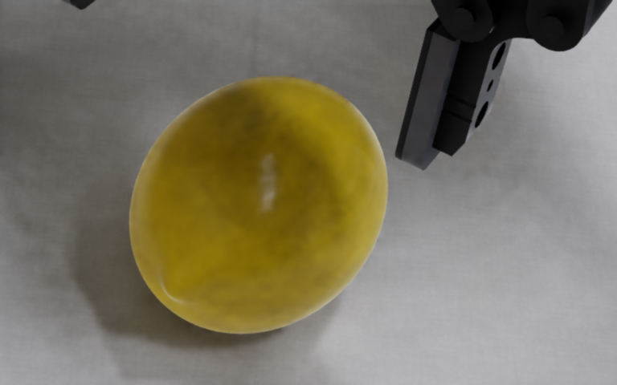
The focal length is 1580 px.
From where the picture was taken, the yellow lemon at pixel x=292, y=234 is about 380mm away.
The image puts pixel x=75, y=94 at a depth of 486mm.
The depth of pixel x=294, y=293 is 387mm.
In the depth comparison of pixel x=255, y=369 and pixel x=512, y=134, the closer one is pixel x=255, y=369.
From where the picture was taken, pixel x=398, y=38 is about 533mm away.
